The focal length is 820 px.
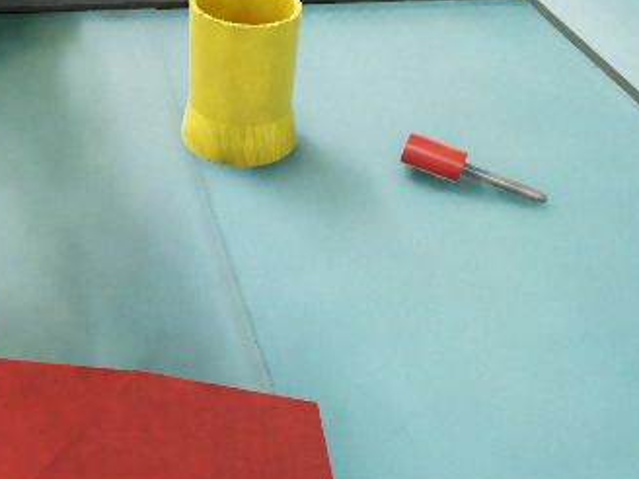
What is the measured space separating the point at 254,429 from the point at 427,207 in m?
0.182

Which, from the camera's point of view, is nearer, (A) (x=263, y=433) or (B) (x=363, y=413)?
(A) (x=263, y=433)

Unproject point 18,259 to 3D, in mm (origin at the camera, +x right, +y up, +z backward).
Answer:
(-108, -7, -291)

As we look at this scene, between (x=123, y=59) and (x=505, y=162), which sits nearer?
(x=505, y=162)

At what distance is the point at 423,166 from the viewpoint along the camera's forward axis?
35.3 cm

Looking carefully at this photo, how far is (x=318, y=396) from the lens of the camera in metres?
0.258

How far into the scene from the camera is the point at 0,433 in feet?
0.436

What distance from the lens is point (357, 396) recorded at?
260 millimetres

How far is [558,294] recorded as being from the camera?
309 mm

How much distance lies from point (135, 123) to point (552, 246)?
188 mm

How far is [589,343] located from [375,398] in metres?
0.084

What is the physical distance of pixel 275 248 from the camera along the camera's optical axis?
312mm

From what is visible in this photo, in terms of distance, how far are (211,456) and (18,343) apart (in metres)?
0.121

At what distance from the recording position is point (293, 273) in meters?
0.302

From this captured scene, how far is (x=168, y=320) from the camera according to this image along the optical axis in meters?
0.276

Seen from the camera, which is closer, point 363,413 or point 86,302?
point 363,413

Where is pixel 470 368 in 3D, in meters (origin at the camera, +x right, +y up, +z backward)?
(0.050, -0.043, -0.274)
